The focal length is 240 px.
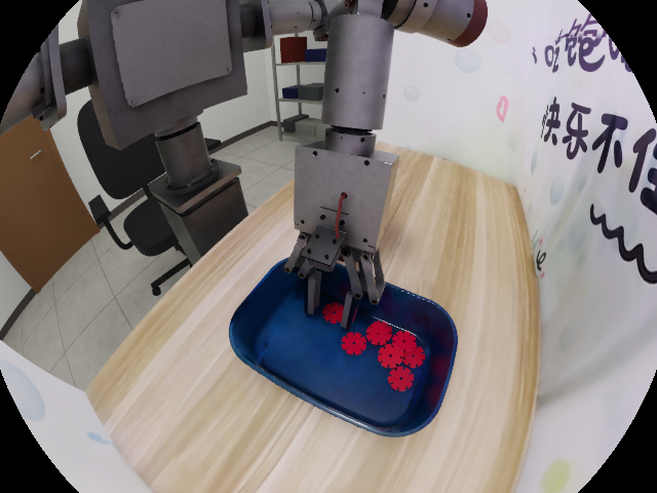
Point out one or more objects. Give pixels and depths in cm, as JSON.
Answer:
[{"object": "dark blue storage box", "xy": [302, 364], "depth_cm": 27.2}, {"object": "red notched disc", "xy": [391, 349], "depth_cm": 27.8}]

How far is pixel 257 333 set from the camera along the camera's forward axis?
294 millimetres

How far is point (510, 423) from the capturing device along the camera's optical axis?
19.1 centimetres

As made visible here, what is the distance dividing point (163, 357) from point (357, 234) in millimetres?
318

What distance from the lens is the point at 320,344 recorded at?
0.291m

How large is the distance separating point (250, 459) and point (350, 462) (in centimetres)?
11.1

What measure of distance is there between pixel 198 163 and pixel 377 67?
406 mm

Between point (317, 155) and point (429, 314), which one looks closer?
point (317, 155)

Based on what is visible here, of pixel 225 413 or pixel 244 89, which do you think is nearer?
pixel 225 413

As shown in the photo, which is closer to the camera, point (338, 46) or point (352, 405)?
point (338, 46)

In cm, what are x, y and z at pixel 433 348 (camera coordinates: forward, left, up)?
(26.7, -13.3, -12.9)

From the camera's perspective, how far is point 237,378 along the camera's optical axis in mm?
258

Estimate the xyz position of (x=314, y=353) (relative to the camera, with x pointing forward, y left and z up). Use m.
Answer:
(0.282, 0.017, -0.134)

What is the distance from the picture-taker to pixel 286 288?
13.12 inches

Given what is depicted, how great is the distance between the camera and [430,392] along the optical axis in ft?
0.689

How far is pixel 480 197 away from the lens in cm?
54.0

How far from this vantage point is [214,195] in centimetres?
45.8

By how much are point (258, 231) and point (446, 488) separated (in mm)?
502
